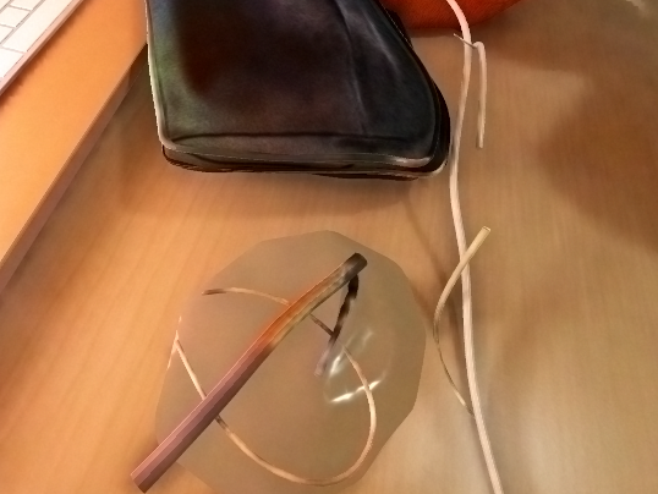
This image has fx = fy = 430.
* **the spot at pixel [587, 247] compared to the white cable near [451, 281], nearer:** The white cable near [451, 281].
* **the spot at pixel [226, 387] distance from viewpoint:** 16.3 cm.
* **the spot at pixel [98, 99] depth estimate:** 21.6 cm.
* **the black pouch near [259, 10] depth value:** 22.9 cm.
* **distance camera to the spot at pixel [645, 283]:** 24.7 cm.
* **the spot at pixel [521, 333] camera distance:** 21.9 cm.
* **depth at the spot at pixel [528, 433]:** 19.6 cm.
